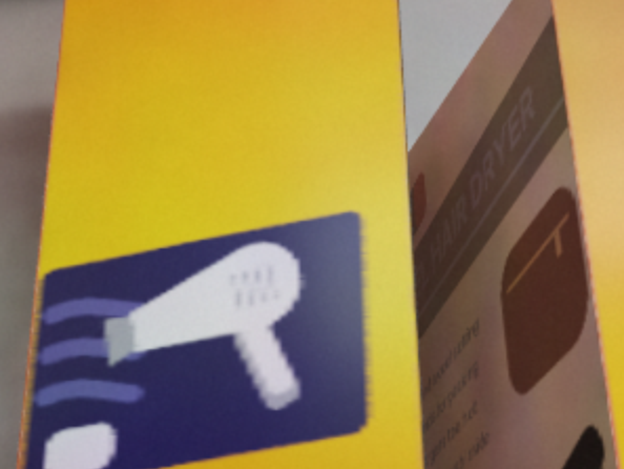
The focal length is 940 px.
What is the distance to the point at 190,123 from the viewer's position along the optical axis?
5.64 inches

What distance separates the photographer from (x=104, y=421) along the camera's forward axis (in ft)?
0.409

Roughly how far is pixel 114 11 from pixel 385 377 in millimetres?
75

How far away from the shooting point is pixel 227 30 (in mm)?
150

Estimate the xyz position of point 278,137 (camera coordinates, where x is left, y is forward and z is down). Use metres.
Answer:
(0.005, 0.142, -0.014)

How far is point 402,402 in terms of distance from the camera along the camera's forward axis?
12.5 centimetres

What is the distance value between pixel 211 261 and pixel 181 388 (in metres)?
0.019

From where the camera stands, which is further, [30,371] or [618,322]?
[618,322]

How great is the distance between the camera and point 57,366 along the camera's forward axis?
5.05 inches

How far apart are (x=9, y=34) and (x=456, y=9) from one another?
0.143 m

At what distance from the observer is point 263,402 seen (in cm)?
12.5

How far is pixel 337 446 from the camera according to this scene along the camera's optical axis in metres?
0.122

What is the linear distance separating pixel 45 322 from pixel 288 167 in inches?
1.66

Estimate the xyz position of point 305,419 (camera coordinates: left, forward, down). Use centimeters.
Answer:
(0.1, 12.4, 2.5)

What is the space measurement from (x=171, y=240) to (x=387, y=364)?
36 millimetres

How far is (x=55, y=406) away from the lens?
12.6cm

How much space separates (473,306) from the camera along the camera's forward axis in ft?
0.634

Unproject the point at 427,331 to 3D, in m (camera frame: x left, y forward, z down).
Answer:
(-0.026, 0.218, 0.022)

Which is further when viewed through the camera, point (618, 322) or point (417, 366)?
point (618, 322)
